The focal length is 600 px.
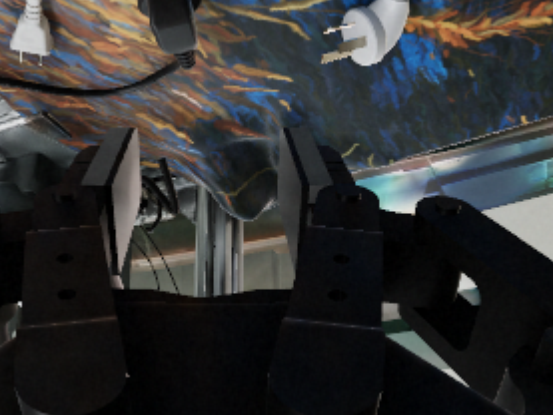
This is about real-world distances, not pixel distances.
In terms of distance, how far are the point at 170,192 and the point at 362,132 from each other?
5.93 inches

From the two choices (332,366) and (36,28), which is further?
(36,28)

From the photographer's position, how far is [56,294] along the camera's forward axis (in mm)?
74

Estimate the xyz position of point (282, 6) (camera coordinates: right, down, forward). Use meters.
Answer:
(0.004, -0.110, 0.318)

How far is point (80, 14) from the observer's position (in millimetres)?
316

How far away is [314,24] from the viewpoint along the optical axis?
0.334 meters

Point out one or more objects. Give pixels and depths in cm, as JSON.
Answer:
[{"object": "white power cord plug", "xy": [38, 28], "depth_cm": 30.8}]

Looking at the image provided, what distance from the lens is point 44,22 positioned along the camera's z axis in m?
0.310

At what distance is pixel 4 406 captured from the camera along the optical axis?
2.50 inches

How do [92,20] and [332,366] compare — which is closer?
[332,366]

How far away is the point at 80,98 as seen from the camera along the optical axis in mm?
391

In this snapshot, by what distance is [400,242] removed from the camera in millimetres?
110

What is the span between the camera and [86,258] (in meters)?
0.083

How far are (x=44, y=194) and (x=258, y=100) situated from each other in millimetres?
303

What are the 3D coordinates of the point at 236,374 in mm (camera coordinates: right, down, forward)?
(-5, 21, 73)

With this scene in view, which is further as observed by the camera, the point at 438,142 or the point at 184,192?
the point at 184,192

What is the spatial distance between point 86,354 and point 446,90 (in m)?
0.377
